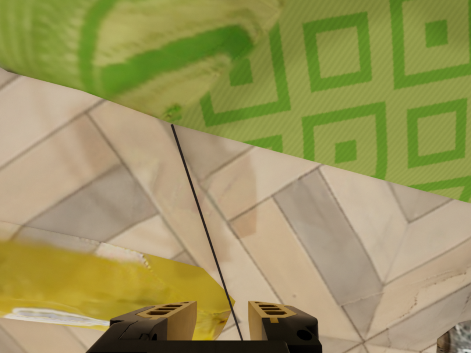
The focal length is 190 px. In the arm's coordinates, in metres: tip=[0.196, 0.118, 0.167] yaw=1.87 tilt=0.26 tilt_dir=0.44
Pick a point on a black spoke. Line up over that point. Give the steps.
Black spoke: at (179, 147)
Spot straight below the gripper: (224, 257)
Offset right in the picture ≈ -0.044 m
Offset up in the picture ≈ 0.120 m
Picture right, in the arm's axes = (cos(yaw), sin(yaw)) = (cos(1.87), sin(1.87)) = (-0.295, 0.956)
Picture up, in the arm's axes = (-sin(yaw), cos(yaw)) = (-0.956, -0.295)
Move = offset right * picture right + offset up * picture up = -0.044 * (-0.295, 0.956) + 0.120 * (-0.956, -0.295) = (-0.102, -0.077) m
New position = tip + move = (0.196, 0.118) + (-0.102, -0.077) = (0.094, 0.041) m
Distance to move = sqrt((-0.102)^2 + (-0.077)^2) = 0.128 m
Lined up already (within 0.02 m)? 0.128 >= 0.02, so no
